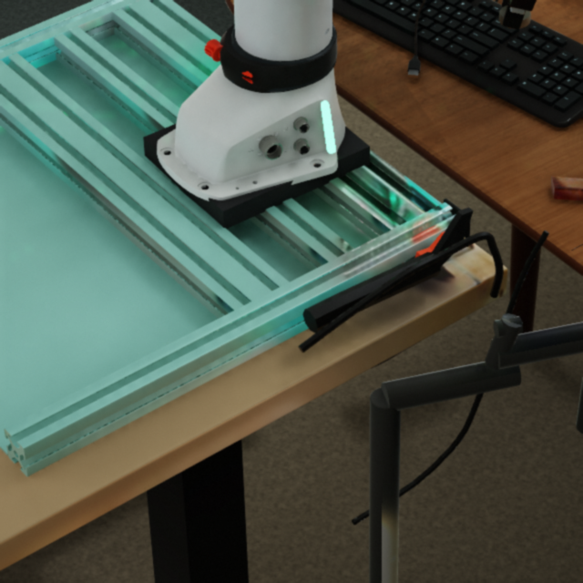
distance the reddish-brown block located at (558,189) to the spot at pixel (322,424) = 0.91 meters
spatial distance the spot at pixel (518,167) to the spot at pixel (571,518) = 0.77 meters
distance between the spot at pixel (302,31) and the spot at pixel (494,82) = 0.36 meters
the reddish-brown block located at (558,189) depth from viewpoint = 2.53 meters
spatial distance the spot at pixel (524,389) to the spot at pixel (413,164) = 0.59 meters
